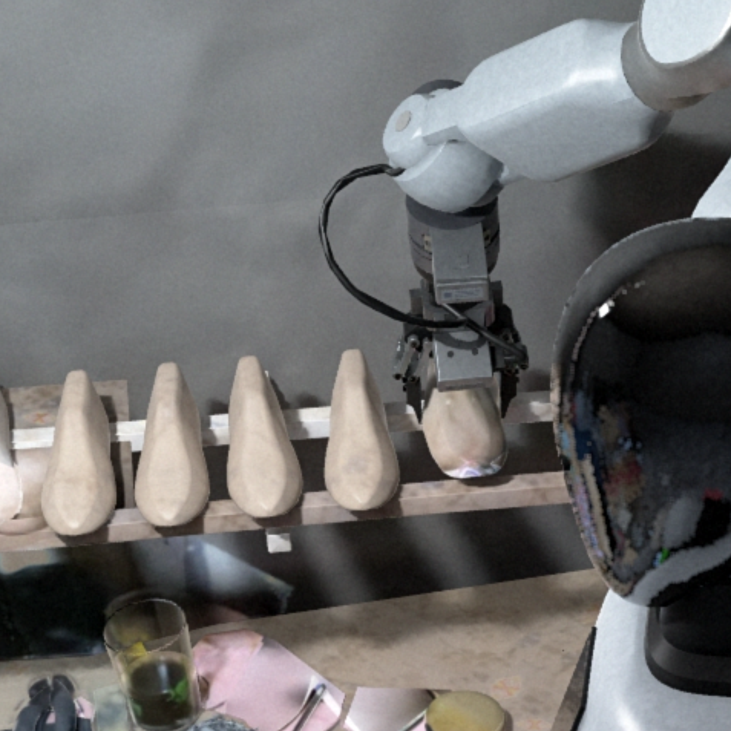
Q1. Work out whether the point at (265, 489) or the point at (673, 305) is the more distant one.
A1. The point at (265, 489).

Q2. Depth of the pink sheet at (245, 687) from the viewer? Measure in cm.
A2. Around 262 centimetres.

Q3. The point at (540, 37) from the pink sheet at (245, 687), distance? Measure in cm.
A3. Around 79 centimetres.

Q4. please estimate depth for the point at (468, 422)
Measure in cm.
A4. Around 240 centimetres.

Q5. Depth to the point at (419, 336), please. Measure in cm.
A5. Around 236 centimetres.

Q6. Need depth of the point at (540, 37) from the camera. Measure in cm.
A6. Around 211 centimetres.

